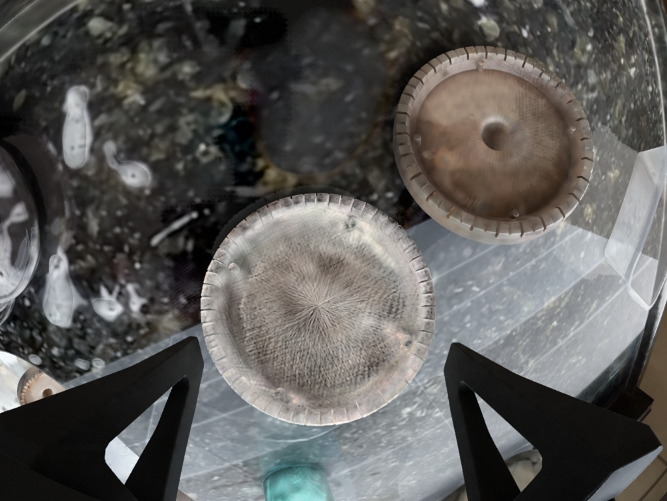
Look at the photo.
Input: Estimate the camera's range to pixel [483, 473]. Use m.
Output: 0.08
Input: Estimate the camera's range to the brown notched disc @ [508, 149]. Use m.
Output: 0.11
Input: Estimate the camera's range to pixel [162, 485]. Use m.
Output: 0.07
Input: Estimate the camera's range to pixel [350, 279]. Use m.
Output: 0.12
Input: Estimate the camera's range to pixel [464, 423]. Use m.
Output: 0.09
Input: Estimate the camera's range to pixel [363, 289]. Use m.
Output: 0.12
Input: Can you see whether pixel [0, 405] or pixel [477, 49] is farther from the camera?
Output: pixel [0, 405]
